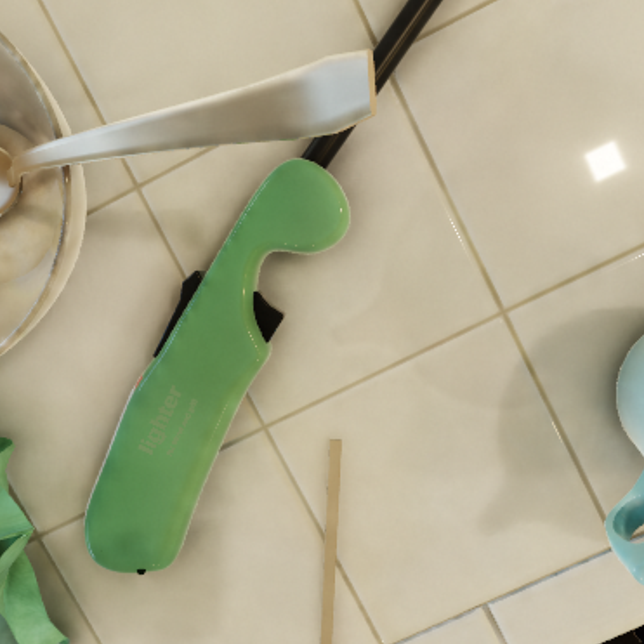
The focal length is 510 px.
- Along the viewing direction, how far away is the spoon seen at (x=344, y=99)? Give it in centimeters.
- Approximately 10.1 cm.
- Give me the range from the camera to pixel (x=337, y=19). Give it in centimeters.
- Close to 19.7 cm.
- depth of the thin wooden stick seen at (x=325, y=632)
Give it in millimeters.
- Roughly 226 mm from the viewpoint.
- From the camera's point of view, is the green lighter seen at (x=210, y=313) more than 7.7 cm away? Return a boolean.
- true
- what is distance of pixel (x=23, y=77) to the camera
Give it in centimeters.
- Looks like 16.6 cm.
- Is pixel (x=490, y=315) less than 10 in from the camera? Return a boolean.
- true
